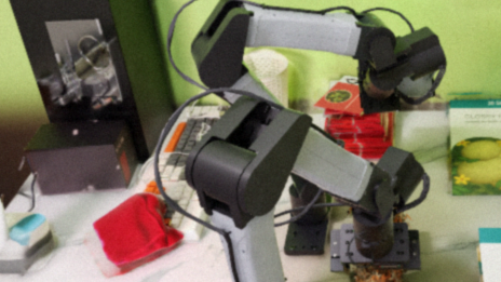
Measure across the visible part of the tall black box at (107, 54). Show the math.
True size: about 26.2 cm
Edges: (32, 72), (156, 43)
Size in the image = sqrt((156 - 32)^2 + (72 - 43)^2) = 127 px
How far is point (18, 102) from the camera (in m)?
1.793
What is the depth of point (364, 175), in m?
0.977
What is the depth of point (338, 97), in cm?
154.1
